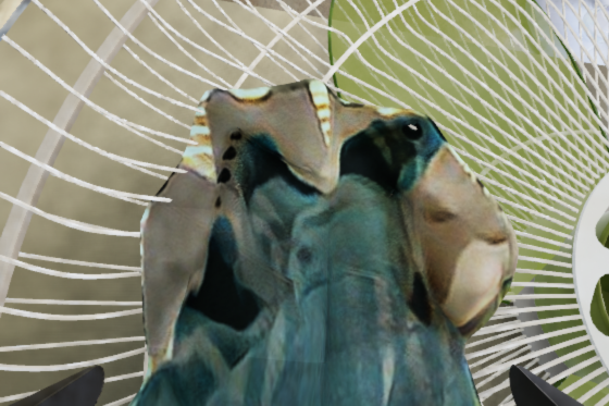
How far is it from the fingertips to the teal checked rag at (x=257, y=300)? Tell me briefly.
0.8 inches away.
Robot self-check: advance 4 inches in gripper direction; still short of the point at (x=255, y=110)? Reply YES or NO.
NO
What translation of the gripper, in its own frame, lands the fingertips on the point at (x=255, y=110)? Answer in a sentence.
It's 0.9 inches left, 2.3 inches up and 1.8 inches forward.
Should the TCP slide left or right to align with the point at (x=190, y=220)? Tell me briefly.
Easy: left.
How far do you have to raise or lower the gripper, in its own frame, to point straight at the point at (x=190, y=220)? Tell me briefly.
About 1.0 inches up.
